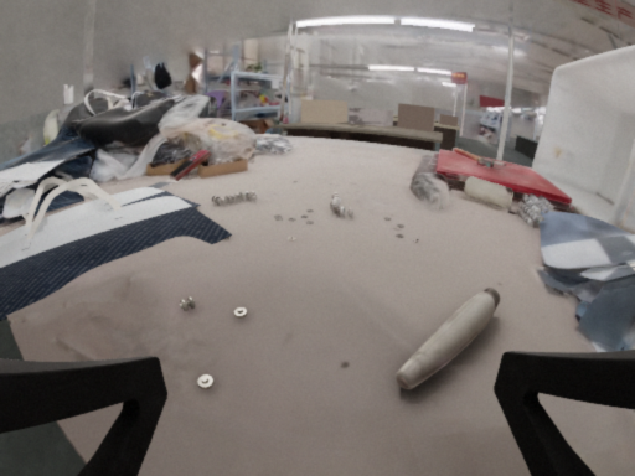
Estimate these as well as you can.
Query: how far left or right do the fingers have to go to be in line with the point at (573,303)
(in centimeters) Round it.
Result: Maybe 32 cm right.
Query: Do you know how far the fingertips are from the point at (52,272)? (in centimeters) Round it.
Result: approx 44 cm
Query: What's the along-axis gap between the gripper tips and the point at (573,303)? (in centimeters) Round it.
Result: 18 cm.
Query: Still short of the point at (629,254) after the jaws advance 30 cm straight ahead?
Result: no
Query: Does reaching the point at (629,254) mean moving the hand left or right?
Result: Right.
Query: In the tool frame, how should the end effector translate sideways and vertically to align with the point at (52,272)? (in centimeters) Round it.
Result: Move the gripper 39 cm left and 3 cm down.
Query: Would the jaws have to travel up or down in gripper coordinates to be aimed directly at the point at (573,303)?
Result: Move the gripper down.
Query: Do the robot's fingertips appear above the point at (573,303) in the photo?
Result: No.
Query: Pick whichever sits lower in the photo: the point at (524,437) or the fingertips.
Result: In the photo, the point at (524,437) appears lower than the fingertips.
